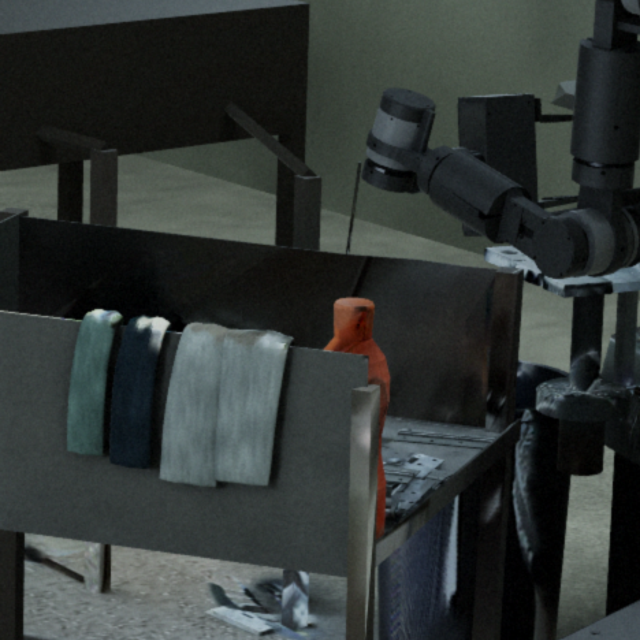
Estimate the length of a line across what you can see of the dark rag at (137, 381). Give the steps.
Actual span ≈ 17.1 cm
Edge pixels: (125, 466), (147, 315)
Span in the image = √((147 - 125)² + (466 - 315)²) = 153 px
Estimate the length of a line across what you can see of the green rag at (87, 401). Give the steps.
Actual span ≈ 16.5 cm
Edge pixels: (80, 453), (102, 310)
Span in the image = √((102 - 80)² + (453 - 310)²) = 145 px
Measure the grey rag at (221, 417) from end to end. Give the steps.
Actual span ≈ 18.0 cm
Edge pixels: (209, 486), (237, 329)
Span in the image = √((237 - 209)² + (486 - 329)²) = 159 px
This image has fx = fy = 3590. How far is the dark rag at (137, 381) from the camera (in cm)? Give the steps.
Distance = focal length · actual span / span in the image = 3590 · 17.1 / 153 = 401.2 cm
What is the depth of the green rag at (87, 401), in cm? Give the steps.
Distance = focal length · actual span / span in the image = 3590 · 16.5 / 145 = 408.5 cm
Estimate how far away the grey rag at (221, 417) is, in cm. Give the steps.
Distance = focal length · actual span / span in the image = 3590 · 18.0 / 159 = 406.4 cm
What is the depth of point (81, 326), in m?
3.975
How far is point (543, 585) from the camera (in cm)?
488.9
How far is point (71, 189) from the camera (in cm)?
599.4
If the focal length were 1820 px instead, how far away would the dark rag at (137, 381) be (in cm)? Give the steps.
Distance = focal length · actual span / span in the image = 1820 · 17.1 / 153 = 203.4 cm
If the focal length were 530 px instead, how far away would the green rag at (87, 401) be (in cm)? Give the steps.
Distance = focal length · actual span / span in the image = 530 · 16.5 / 145 = 60.3 cm
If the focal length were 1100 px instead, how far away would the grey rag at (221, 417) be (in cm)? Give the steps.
Distance = focal length · actual span / span in the image = 1100 · 18.0 / 159 = 124.5 cm
